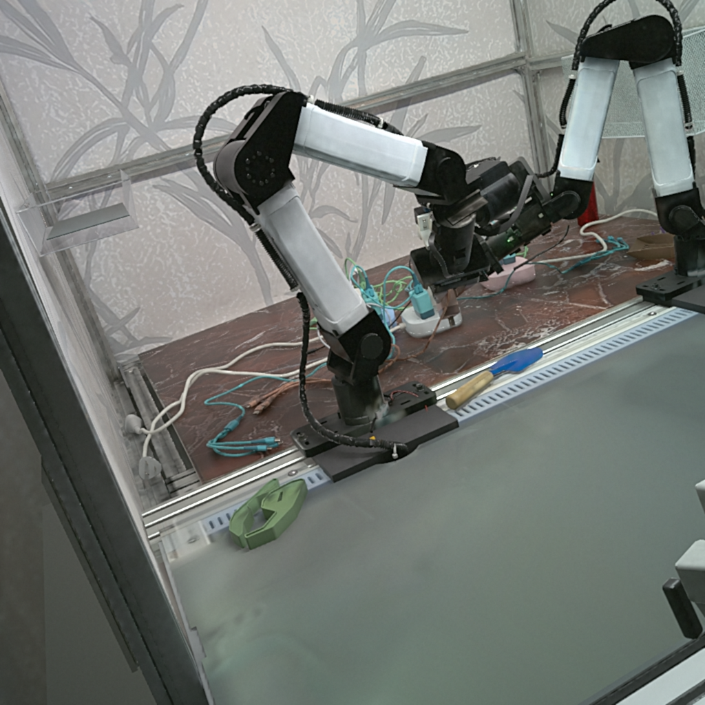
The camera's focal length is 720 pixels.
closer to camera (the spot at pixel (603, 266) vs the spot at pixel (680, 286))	The spot at pixel (680, 286).
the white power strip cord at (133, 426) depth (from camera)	126.8 cm.
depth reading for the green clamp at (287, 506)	83.6 cm.
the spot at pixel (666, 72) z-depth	103.8 cm.
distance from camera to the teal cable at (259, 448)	100.7 cm.
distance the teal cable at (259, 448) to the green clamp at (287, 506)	18.5 cm.
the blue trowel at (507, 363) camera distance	105.5 cm.
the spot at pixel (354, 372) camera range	92.1 cm.
